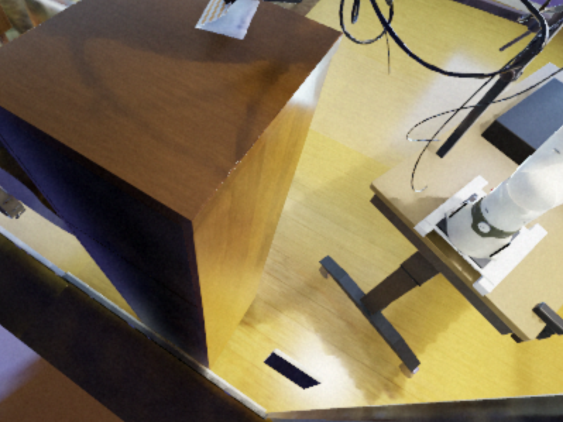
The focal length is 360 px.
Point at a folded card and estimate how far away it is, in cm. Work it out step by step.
Position in the image: (244, 11)
Edge pixels: (209, 1), (249, 21)
Size in the image = √((249 − 209)² + (21 − 1)²) = 45 px
Physical size ≈ 6.7 cm
Depth = focal length × physical size / size in the image = 360 × 6.7 / 45 = 53.6 cm
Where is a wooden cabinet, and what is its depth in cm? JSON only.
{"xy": [208, 160], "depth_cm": 41.9}
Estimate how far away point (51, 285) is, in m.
1.76
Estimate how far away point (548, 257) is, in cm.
112.1
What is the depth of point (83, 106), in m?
0.45
